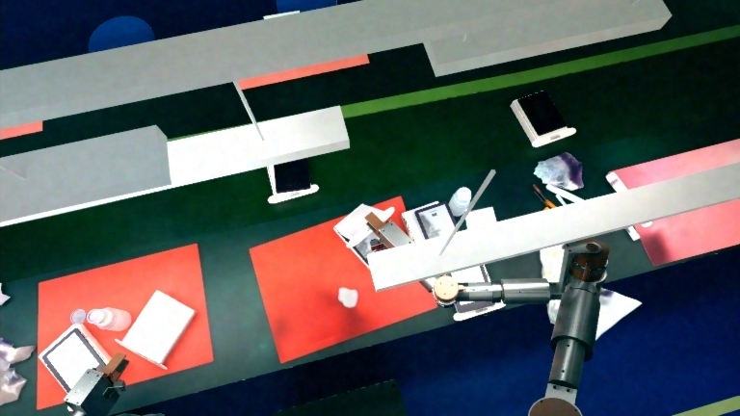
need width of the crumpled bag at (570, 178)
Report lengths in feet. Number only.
0.5
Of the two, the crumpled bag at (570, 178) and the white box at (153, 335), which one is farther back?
crumpled bag
